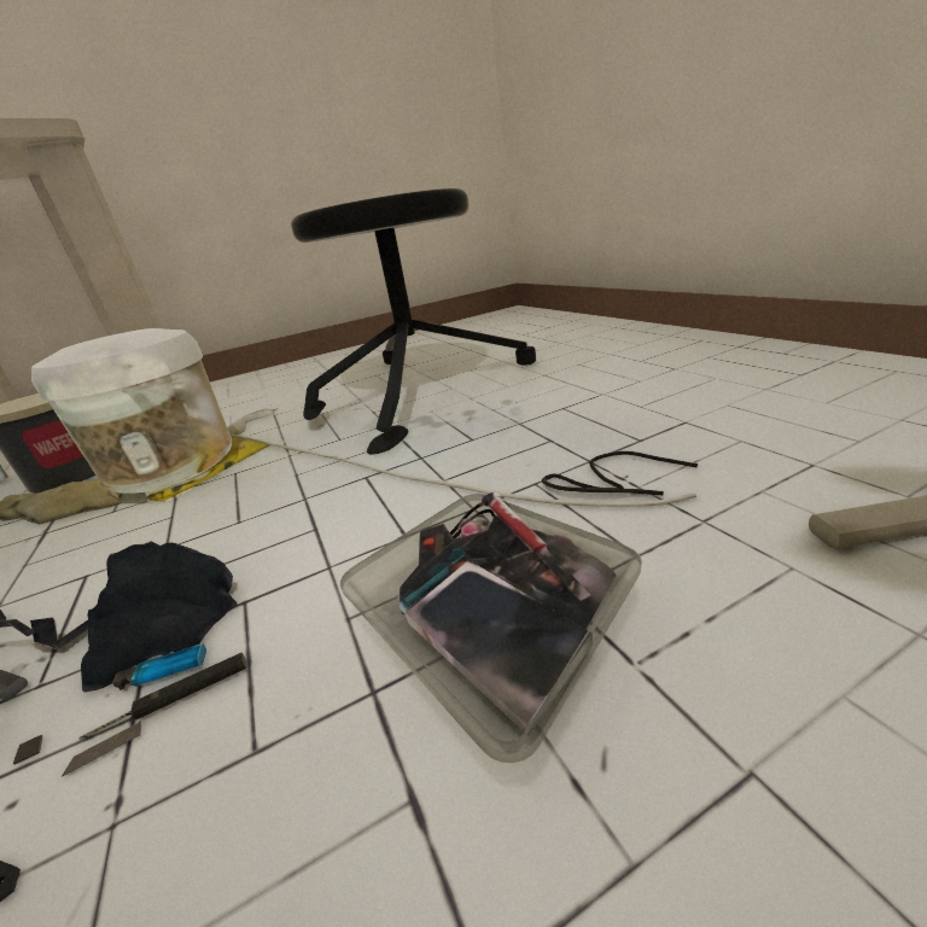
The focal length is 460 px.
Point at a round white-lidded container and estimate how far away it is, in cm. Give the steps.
Pixel: (158, 408)
Edges: (105, 337), (159, 488)
Size in the image = √((159 - 105)² + (488 - 337)²) = 160 px
Physical size ≈ 25.8 cm
Distance = focal length × physical size / size in the image = 460 × 25.8 / 160 = 74.2 cm
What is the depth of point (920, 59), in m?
0.741
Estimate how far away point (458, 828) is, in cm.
30.2
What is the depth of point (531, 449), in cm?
76.7
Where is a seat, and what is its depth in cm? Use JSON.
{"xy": [407, 208], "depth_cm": 84.3}
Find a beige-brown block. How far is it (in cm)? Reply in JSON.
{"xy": [885, 522], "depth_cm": 45.9}
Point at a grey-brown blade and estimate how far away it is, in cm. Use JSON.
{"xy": [95, 751], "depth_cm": 39.0}
